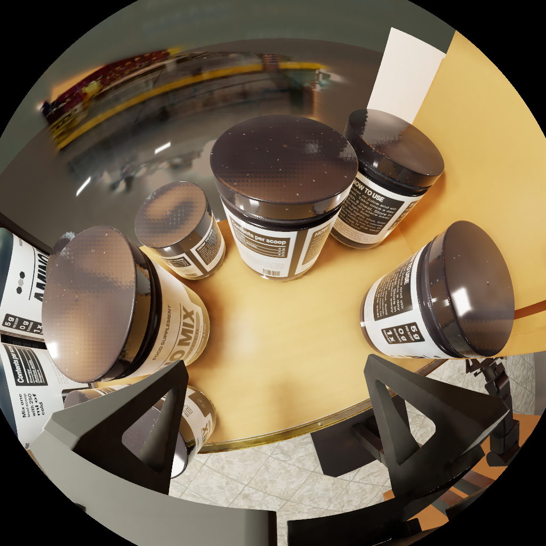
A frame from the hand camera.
claw tip to the white card at <398, 97> distance (m) = 0.397
shift to point the gripper at point <225, 177> (m; positive means right and up) = -0.035, 0.102
end effector lateral offset to point <234, 305> (m; use signs: + is right) = -0.052
point <231, 310> lateral side relative to the gripper = left
point <231, 310> forward distance from tips along the gripper's pointing direction (m) = 0.174
